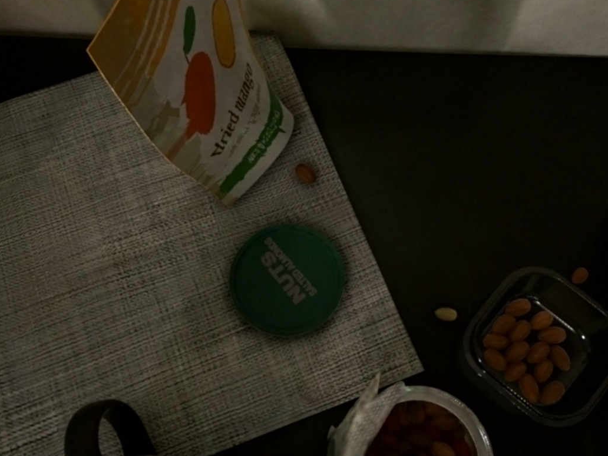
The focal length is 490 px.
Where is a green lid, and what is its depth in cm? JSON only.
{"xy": [298, 296], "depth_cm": 35.7}
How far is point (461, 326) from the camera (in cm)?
35.9
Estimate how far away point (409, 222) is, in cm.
38.0
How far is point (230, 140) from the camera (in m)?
0.334
